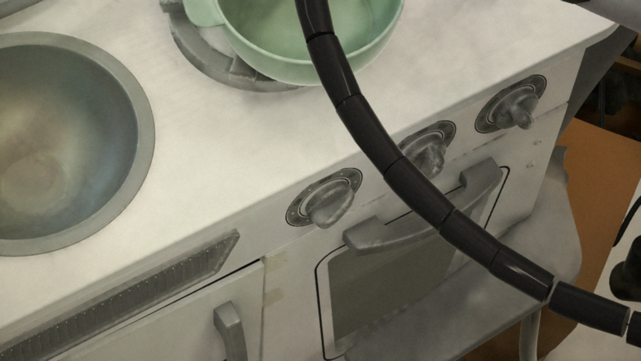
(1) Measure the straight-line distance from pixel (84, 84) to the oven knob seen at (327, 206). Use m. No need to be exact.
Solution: 0.18 m.
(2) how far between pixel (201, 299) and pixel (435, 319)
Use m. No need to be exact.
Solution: 0.23 m.
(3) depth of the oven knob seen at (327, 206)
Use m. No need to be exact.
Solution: 1.01 m.
